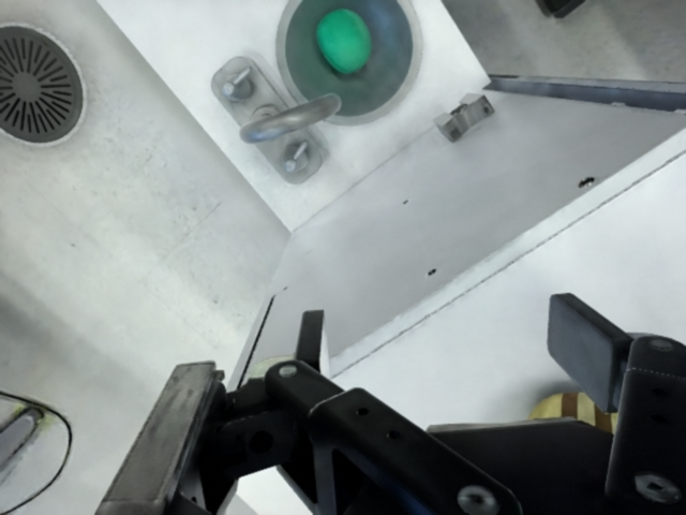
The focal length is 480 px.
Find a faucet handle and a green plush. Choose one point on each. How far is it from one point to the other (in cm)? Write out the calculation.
Faucet handle: pixel (233, 89), depth ~ 50.2 cm
Green plush: pixel (353, 54), depth ~ 55.1 cm
Offset across the image ~ 13.9 cm
Depth offset = 55.1 - 50.2 = 4.9 cm
Straight-line distance = sqrt(offset across the image**2 + depth offset**2) = sqrt(13.9**2 + 4.9**2) = 14.7 cm
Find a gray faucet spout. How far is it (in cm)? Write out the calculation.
Position in the image: (253, 135)
Opposite edges: (240, 136), (341, 102)
Size in pixels = sqrt((341 - 240)**2 + (136 - 102)**2) = 107 px
True size ~ 10.1 cm
Depth = focal length * true size / size in pixels = 480 * 10.1 / 107 = 45.3 cm
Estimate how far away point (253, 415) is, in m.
0.11
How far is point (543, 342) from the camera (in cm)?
24.2
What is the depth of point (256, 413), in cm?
11.0
